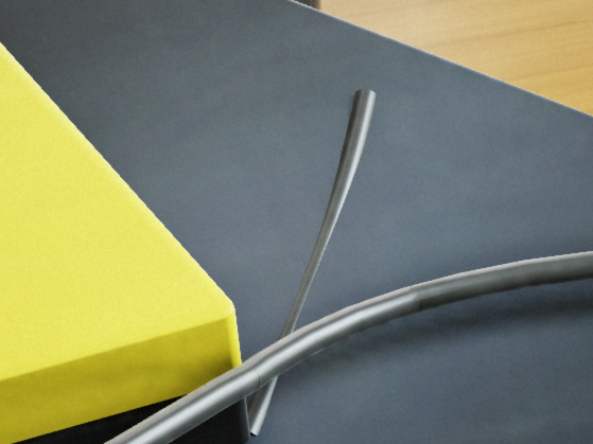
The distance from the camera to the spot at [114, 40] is 47.7 cm.
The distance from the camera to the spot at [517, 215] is 43.4 cm.
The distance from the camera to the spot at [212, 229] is 43.6 cm.
